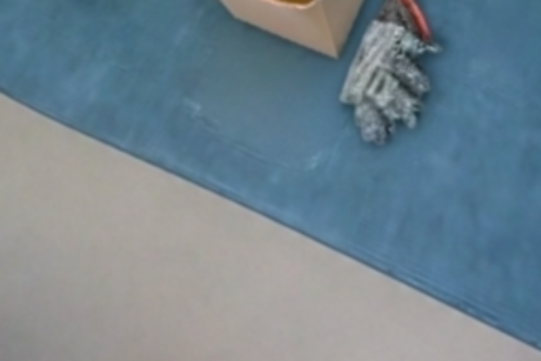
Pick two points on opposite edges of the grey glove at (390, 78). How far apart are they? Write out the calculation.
Actual size ≈ 13.6 cm
Edges: (365, 141), (418, 10)
Size in pixels = √((418 - 365)² + (141 - 10)²) = 141 px
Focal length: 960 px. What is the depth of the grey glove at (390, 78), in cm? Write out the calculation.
Distance from the camera = focal length × actual size / size in pixels = 960 × 13.6 / 141 = 92.6 cm
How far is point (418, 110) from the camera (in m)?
0.90
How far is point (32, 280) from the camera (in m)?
1.75
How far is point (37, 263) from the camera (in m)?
1.76
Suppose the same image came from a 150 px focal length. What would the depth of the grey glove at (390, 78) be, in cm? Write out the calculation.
Distance from the camera = focal length × actual size / size in pixels = 150 × 13.6 / 141 = 14.5 cm
